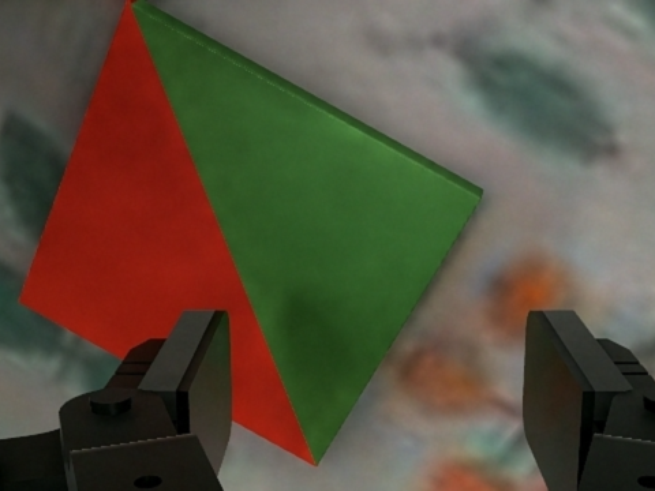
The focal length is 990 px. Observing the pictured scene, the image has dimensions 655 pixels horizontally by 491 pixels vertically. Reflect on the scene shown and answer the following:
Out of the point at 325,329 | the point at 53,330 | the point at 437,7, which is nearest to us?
the point at 437,7

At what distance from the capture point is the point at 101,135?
18.6 cm

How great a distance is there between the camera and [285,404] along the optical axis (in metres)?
0.201

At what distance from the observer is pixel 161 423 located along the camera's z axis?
11.3 centimetres

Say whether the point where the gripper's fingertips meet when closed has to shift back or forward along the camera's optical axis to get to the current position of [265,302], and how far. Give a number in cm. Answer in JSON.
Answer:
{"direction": "forward", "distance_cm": 3.4}

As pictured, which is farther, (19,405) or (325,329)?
(19,405)

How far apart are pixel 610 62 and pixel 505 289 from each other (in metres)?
0.046

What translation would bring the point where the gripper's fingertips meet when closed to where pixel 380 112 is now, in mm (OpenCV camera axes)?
(1, -45, 17)

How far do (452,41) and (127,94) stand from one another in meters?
0.060

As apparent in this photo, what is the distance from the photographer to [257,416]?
0.670ft

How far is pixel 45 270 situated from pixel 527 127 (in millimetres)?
101

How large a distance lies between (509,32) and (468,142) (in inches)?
0.81

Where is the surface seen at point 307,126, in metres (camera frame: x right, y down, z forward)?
(-0.003, -0.021, 0.175)

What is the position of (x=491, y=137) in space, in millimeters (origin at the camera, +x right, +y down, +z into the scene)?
(29, -19, 172)

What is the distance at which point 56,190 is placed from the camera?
0.653 ft

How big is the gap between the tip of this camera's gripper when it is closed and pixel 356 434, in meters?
0.051

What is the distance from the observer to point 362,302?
0.187m

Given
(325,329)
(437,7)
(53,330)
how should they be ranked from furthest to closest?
(53,330) → (325,329) → (437,7)

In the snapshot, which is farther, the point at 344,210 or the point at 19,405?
the point at 19,405

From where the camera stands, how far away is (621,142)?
0.546 ft

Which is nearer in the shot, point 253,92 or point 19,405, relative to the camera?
point 253,92

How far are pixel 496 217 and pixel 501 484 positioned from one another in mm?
59

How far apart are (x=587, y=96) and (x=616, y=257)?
0.099 feet

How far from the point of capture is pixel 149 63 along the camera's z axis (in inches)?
6.98

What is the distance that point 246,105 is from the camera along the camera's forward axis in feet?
0.577

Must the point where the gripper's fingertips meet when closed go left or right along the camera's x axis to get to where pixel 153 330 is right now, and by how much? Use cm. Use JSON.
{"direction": "left", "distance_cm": 4.4}

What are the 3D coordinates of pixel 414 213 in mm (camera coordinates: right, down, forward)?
(15, -6, 176)
